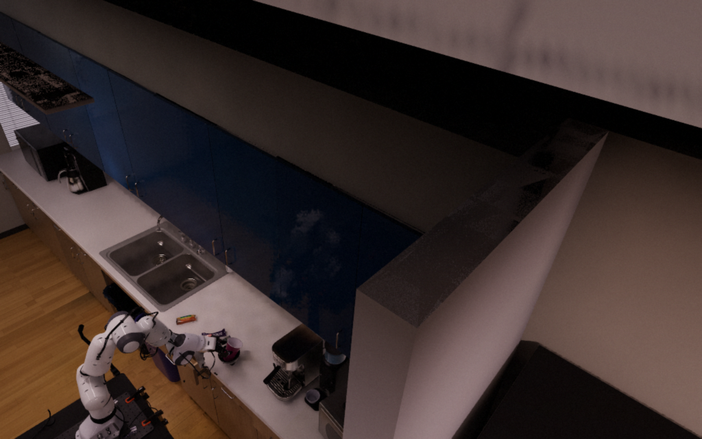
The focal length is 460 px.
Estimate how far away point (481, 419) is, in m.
2.039
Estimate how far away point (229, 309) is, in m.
3.010
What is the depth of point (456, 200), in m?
1.346
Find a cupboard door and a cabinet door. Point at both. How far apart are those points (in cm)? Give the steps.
Cupboard door: pixel (304, 199), depth ≈ 178.6 cm
Cabinet door: pixel (144, 134), depth ≈ 249.7 cm
Gap across the image ≈ 101.1 cm
Depth gap = 249.7 - 178.6 = 71.1 cm
Distance = √(gap across the image² + depth gap²) = √(101.1² + 71.1²) = 123.6 cm
